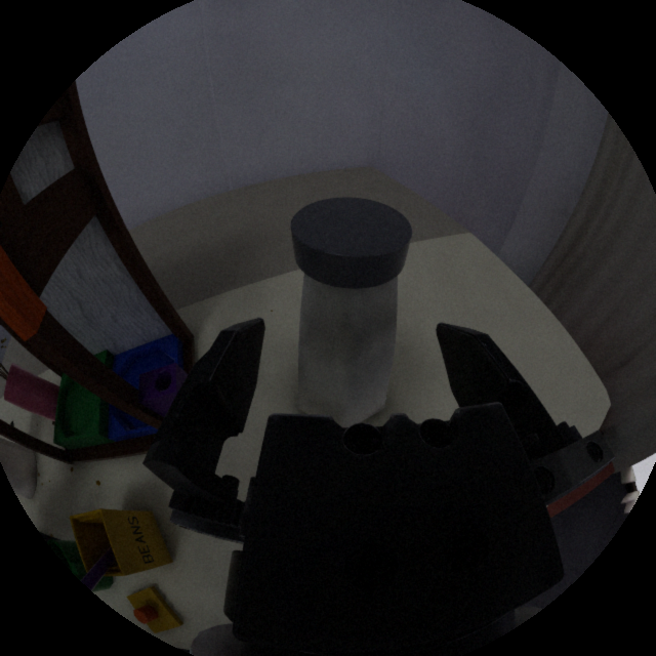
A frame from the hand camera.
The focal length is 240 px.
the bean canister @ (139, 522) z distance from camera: 111 millimeters
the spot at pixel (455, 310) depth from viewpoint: 269 millimeters
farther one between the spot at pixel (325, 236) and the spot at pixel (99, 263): the spot at pixel (99, 263)
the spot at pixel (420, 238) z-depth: 359 millimeters
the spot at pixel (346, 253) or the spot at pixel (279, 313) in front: the spot at pixel (346, 253)
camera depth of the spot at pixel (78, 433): 147 millimeters
